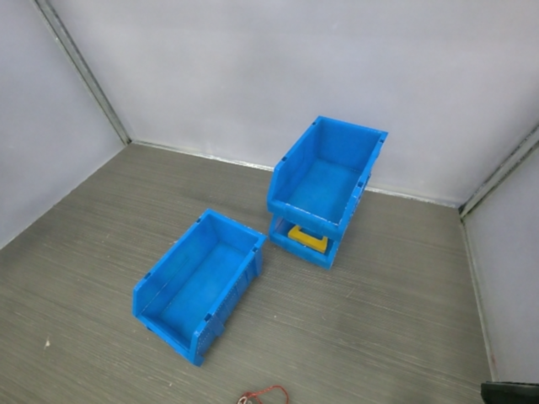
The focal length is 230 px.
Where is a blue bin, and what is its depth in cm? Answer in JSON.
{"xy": [228, 253], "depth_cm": 55.6}
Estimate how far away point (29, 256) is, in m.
0.582
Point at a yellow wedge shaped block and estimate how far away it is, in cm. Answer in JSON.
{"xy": [320, 246], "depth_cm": 53.9}
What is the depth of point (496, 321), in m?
0.474
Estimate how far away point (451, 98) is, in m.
0.480
